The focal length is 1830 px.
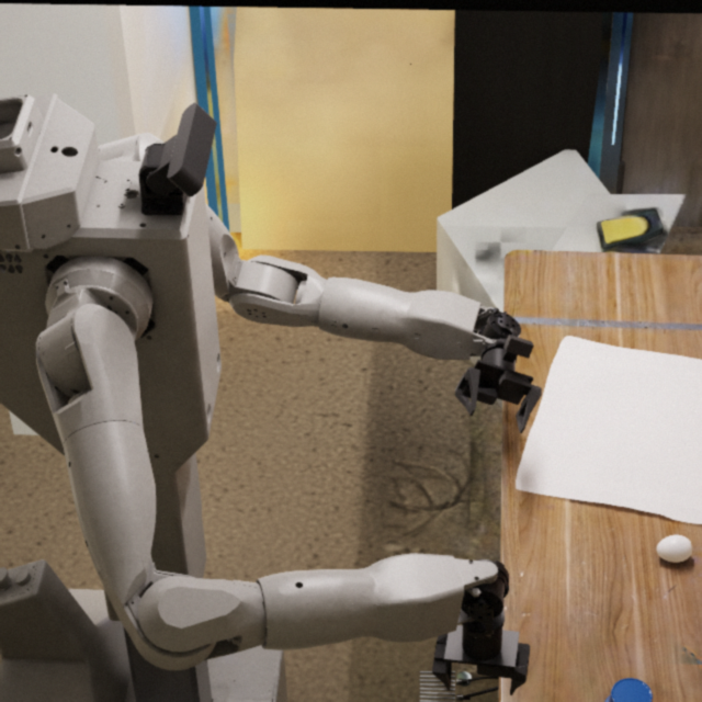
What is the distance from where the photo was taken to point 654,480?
316.1cm

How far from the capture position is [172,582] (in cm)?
243.4

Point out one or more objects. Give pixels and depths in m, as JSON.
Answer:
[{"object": "white egg", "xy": [674, 547], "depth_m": 2.995}, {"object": "white cloth", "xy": [579, 428], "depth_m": 3.263}]

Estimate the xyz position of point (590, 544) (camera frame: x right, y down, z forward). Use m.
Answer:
(0.401, 0.324, 3.057)

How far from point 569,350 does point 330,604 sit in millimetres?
1106

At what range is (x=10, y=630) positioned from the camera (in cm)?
333.5

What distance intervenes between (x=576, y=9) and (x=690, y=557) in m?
1.728

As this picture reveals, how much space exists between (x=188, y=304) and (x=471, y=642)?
2.123 ft

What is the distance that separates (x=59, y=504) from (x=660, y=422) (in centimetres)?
167.3

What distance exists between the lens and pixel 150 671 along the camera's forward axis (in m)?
3.361

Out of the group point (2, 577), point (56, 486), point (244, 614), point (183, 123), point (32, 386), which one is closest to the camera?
point (244, 614)

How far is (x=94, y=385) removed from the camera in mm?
2536

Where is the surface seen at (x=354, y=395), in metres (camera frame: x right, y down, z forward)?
(0.010, 0.112, 4.613)

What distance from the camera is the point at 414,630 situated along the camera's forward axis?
2.508m

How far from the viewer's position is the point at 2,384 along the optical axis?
9.362 feet

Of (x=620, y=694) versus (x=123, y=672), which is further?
(x=123, y=672)

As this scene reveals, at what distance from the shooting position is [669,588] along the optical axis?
2.981m

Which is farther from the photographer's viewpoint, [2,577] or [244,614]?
[2,577]
